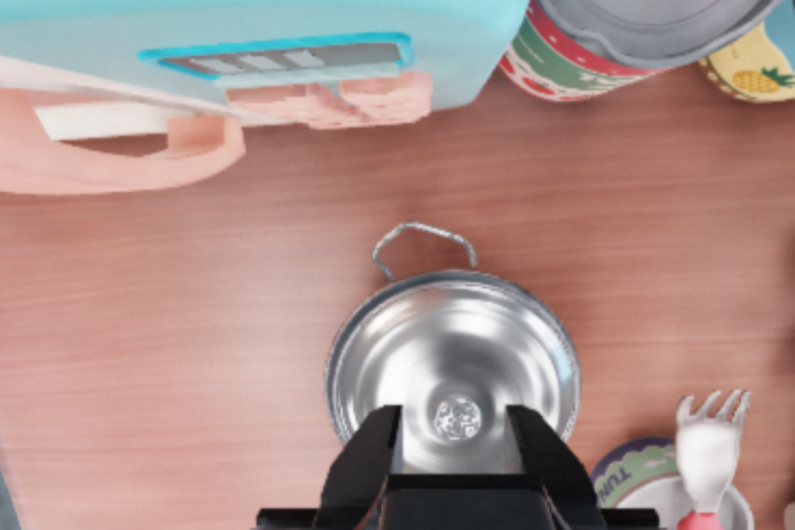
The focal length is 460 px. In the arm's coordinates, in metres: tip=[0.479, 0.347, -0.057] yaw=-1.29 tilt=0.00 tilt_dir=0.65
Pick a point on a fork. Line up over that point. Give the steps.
Fork: at (699, 455)
Spot straight below the gripper: (452, 420)
Error right in the image ≈ 0.100 m
Error up in the image ≈ -0.027 m
Image right, in the arm's axes = (cos(yaw), sin(yaw)) = (cos(-1.29), sin(-1.29)) = (0.277, -0.961)
Image up, in the arm's axes = (-sin(yaw), cos(yaw)) = (0.961, 0.277)
Move = error right * image right + error up * image up = 0.100 * (0.277, -0.961) + (-0.027) * (0.961, 0.277) = (0.002, -0.104) m
New position = tip + move = (0.479, 0.347) + (0.002, -0.104) = (0.481, 0.243) m
Distance to move = sqrt(0.002^2 + (-0.104)^2) = 0.104 m
Already lined up (within 0.02 m)? 0.104 >= 0.02, so no
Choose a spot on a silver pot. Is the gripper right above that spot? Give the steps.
Silver pot: at (533, 298)
Spot straight below the gripper: (452, 420)
Error right in the image ≈ 0.029 m
Error up in the image ≈ 0.039 m
Image right, in the arm's axes = (cos(yaw), sin(yaw)) = (cos(-1.29), sin(-1.29)) = (0.277, -0.961)
Image up, in the arm's axes = (-sin(yaw), cos(yaw)) = (0.961, 0.277)
Move = error right * image right + error up * image up = 0.029 * (0.277, -0.961) + 0.039 * (0.961, 0.277) = (0.046, -0.017) m
New position = tip + move = (0.479, 0.347) + (0.046, -0.017) = (0.525, 0.330) m
Distance to move = sqrt(0.046^2 + (-0.017)^2) = 0.049 m
Lined up (within 0.02 m)? 0.049 >= 0.02, so no
